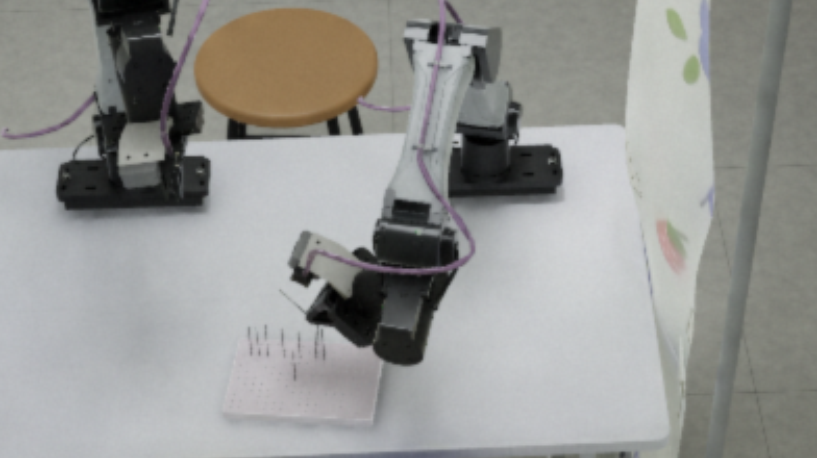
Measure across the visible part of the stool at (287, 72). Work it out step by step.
True span ~ 30.4 cm
Endpoints: (194, 77), (376, 69)
Span in the image = sqrt((376 - 194)**2 + (77 - 69)**2) = 182 px
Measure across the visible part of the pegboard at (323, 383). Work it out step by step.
True span ~ 17.7 cm
Endpoints: (231, 378), (379, 386)
Span in the image = sqrt((379 - 231)**2 + (386 - 378)**2) = 148 px
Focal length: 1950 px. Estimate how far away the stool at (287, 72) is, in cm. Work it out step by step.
Depth = focal length * true span / span in the image = 1950 * 30.4 / 182 = 325.7 cm
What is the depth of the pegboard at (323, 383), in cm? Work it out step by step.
Depth = focal length * true span / span in the image = 1950 * 17.7 / 148 = 233.2 cm
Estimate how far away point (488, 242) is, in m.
2.50
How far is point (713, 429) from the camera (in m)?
2.17
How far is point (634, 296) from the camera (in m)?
2.42
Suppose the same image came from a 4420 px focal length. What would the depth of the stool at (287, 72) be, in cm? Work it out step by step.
Depth = focal length * true span / span in the image = 4420 * 30.4 / 182 = 738.3 cm
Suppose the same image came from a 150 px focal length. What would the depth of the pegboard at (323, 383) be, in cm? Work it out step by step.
Depth = focal length * true span / span in the image = 150 * 17.7 / 148 = 17.9 cm
